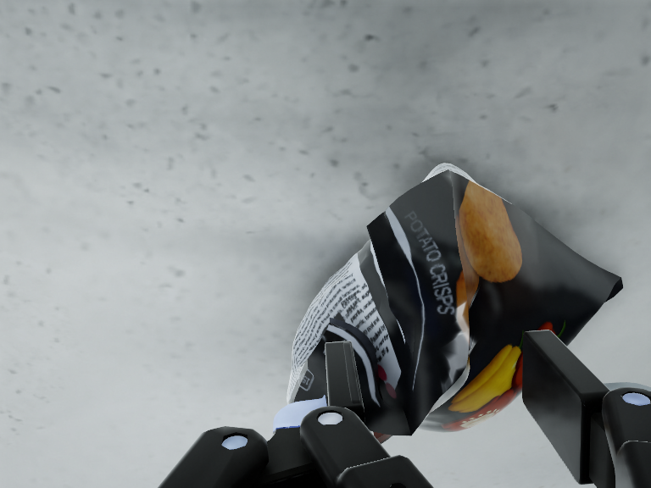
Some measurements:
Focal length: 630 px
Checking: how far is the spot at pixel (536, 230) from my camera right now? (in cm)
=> Approximately 23 centimetres
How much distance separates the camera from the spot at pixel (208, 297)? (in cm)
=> Approximately 25 centimetres
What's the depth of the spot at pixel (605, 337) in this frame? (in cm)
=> Approximately 29 centimetres
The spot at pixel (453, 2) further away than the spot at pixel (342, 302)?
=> No
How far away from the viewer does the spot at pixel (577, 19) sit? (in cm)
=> Approximately 19 centimetres
